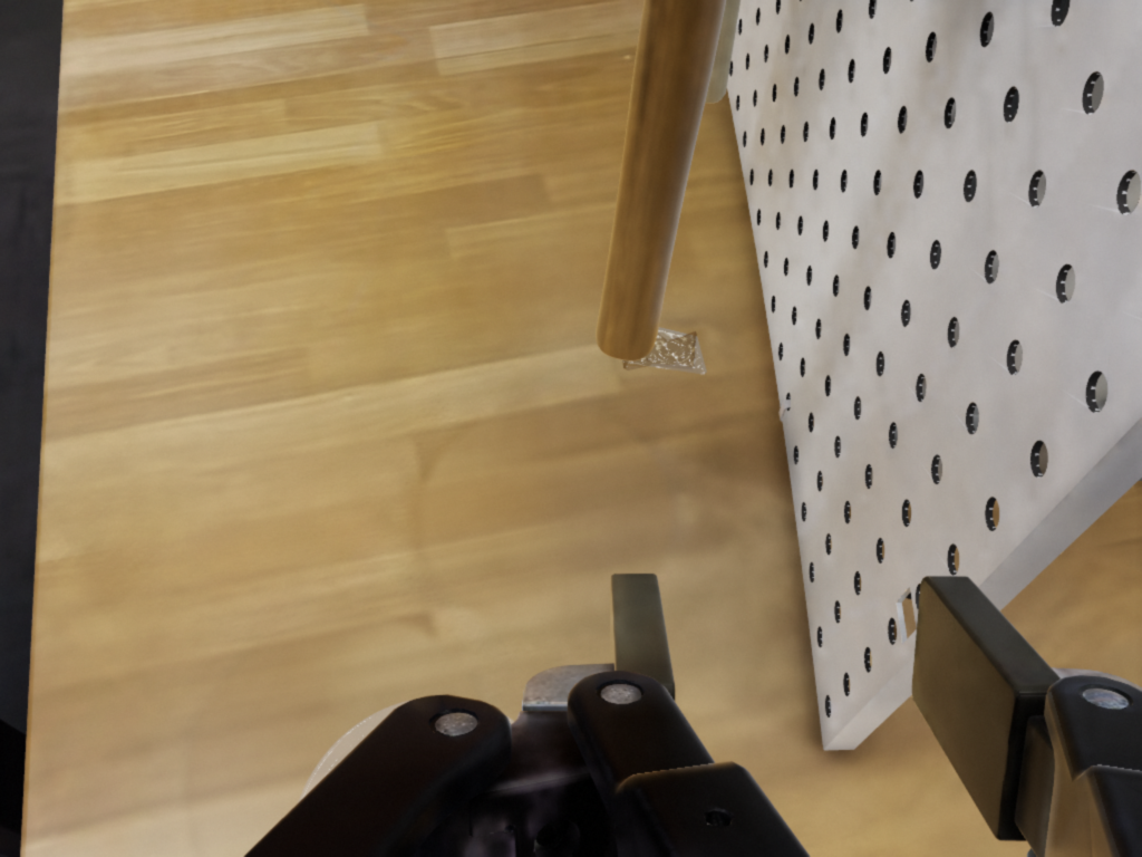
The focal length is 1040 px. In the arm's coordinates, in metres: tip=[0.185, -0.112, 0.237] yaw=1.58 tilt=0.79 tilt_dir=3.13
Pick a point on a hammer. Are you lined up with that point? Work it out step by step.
Hammer: pixel (688, 25)
Spot straight below the gripper: (666, 851)
Error right in the picture ≈ -0.008 m, after correcting for the viewing angle (in raw pixels, the point is right of the landing spot)
Error up in the picture ≈ 0.154 m
Picture right, in the arm's axes = (cos(yaw), sin(yaw)) = (cos(1.58), sin(1.58)) = (-0.009, 1.000)
Picture up, in the arm's axes = (-sin(yaw), cos(yaw)) = (-1.000, -0.009)
Move = error right * picture right + error up * picture up = -0.008 * (-0.009, 1.000) + 0.154 * (-1.000, -0.009) = (-0.154, -0.009) m
New position = tip + move = (0.185, -0.112) + (-0.154, -0.009) = (0.031, -0.121) m
Distance to move = sqrt((-0.154)^2 + (-0.009)^2) = 0.154 m
Lined up (within 0.02 m)? 0.154 >= 0.02, so no
